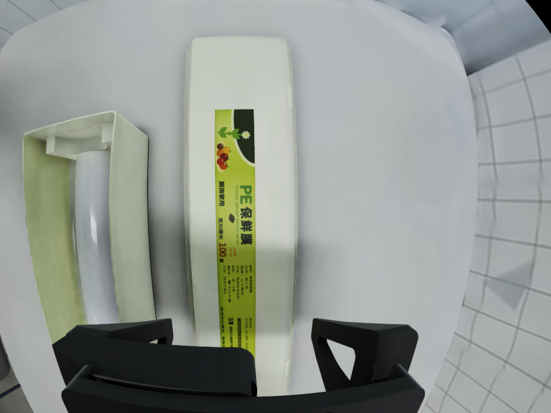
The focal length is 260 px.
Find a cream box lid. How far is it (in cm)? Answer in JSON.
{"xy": [223, 283], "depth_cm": 18.9}
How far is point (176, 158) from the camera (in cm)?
20.1
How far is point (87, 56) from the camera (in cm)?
18.0
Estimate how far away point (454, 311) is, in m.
0.229
